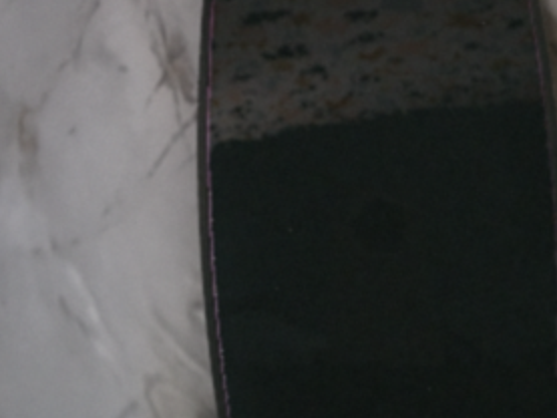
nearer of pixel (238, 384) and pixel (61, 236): pixel (238, 384)
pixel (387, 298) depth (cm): 8.8
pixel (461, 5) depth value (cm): 8.6
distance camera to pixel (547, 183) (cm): 8.2
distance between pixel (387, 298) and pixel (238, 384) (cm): 3.6
